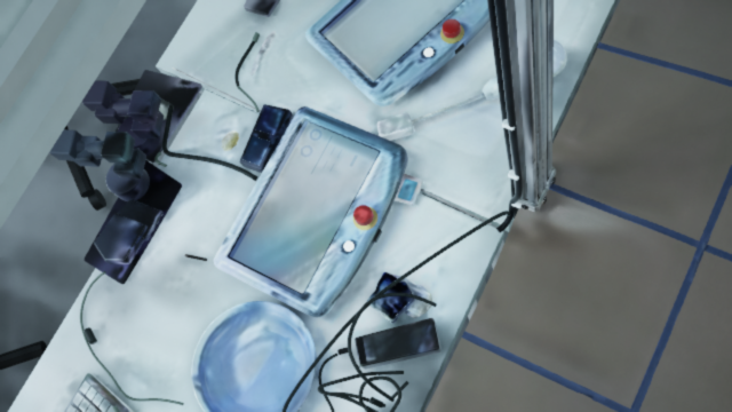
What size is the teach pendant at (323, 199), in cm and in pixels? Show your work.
Physical span ≈ 30.2 cm
Endpoints: (270, 295), (363, 129)
Apparent span = √((363 - 270)² + (295 - 129)²) = 190 px
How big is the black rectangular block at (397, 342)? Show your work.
Physical span ≈ 12.2 cm
Endpoints: (356, 352), (437, 334)
Apparent span = √((437 - 356)² + (352 - 334)²) = 83 px
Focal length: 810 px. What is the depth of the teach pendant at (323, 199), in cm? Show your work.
Distance = focal length × physical span / apparent span = 810 × 30.2 / 190 = 128.7 cm
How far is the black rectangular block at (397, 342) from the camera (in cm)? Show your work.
Distance = focal length × physical span / apparent span = 810 × 12.2 / 83 = 119.1 cm
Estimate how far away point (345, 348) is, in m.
1.20
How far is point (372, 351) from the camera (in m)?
1.18
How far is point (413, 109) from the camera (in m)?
1.34
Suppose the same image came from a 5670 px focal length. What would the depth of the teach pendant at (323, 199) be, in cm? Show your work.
Distance = focal length × physical span / apparent span = 5670 × 30.2 / 190 = 901.2 cm
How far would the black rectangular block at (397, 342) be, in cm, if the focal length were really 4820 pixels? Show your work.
Distance = focal length × physical span / apparent span = 4820 × 12.2 / 83 = 708.5 cm
